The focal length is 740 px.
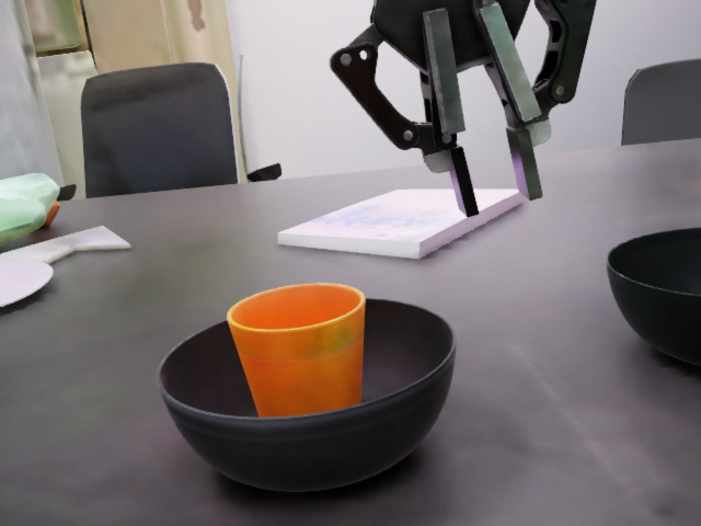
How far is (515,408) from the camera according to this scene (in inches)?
18.25

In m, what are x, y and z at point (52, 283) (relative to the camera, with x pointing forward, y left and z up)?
(0.884, 0.358, -0.024)

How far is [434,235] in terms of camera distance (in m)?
0.826

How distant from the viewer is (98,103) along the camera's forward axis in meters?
2.047

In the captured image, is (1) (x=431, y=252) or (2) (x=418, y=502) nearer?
(2) (x=418, y=502)

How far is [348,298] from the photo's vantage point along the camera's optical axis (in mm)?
442

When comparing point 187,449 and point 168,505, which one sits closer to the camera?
point 168,505

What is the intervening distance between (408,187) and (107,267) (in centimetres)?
51.7

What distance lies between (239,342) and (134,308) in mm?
383

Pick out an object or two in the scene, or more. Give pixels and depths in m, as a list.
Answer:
- black bowl [363, 439]: 0.358 m
- orange cup [300, 344]: 0.387 m
- white plate [27, 282]: 0.881 m

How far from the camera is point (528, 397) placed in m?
0.476

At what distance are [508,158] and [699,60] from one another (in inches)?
32.30

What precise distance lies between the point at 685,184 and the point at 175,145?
1400mm

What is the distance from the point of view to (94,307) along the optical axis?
0.770 m

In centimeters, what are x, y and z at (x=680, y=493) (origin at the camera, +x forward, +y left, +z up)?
(36.2, -16.2, -11.3)

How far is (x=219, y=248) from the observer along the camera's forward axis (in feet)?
3.157

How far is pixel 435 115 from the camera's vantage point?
36.9cm

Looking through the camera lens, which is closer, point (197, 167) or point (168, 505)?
point (168, 505)
